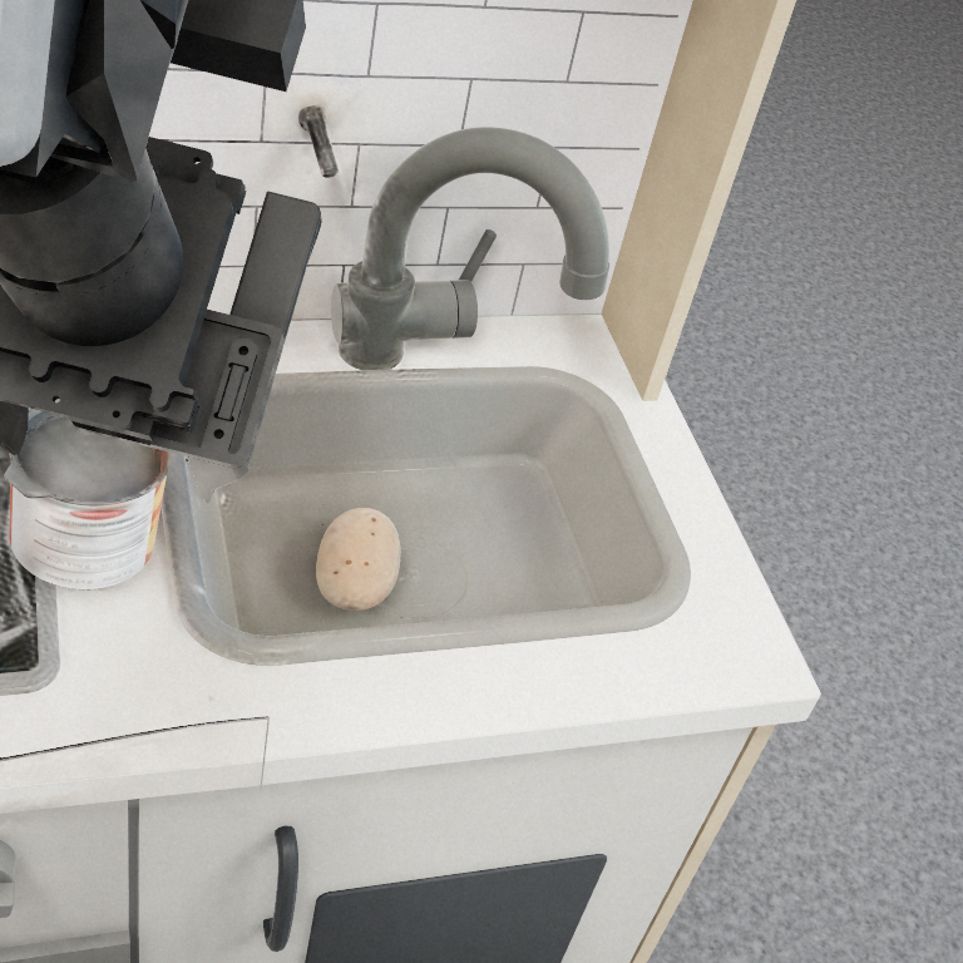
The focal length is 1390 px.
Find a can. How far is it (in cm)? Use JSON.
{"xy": [45, 524], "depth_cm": 57.3}
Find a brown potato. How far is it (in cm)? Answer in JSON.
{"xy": [355, 556], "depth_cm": 67.0}
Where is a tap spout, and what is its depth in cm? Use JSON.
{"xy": [391, 213], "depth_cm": 67.2}
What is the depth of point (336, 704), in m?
0.584
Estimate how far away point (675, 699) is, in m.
0.617
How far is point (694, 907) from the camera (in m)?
1.272
